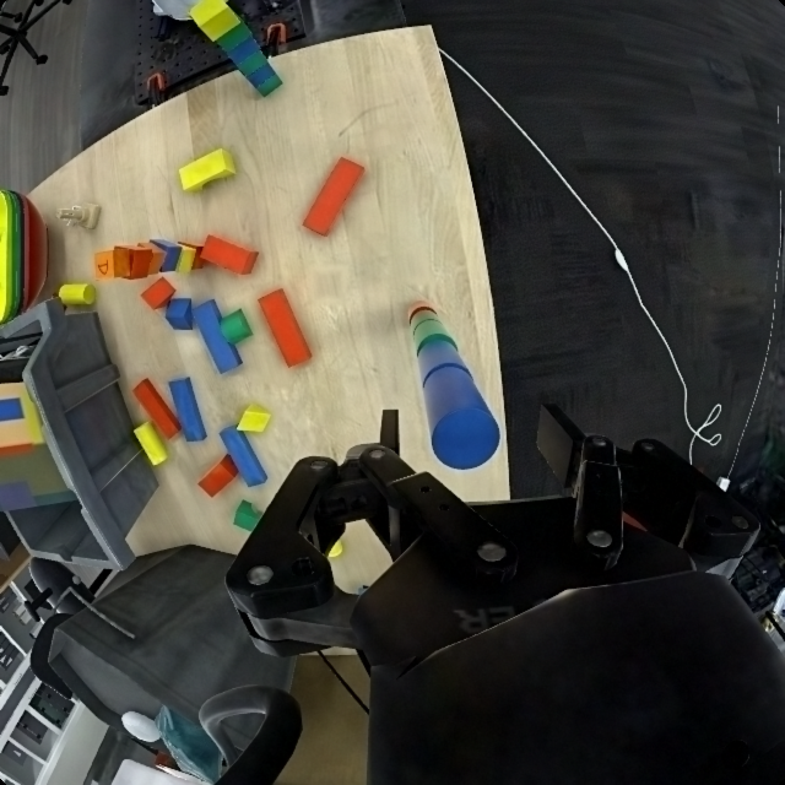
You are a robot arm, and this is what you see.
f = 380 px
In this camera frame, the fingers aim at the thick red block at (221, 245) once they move up.
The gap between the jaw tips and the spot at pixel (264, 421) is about 36.8 cm.
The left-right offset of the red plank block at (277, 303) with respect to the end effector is 17.1 cm to the left.
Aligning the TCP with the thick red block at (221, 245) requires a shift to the left.
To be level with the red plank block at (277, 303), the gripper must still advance 26.7 cm.
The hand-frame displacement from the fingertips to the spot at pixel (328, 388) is 11.9 cm to the left, 8.6 cm down and 28.0 cm forward.
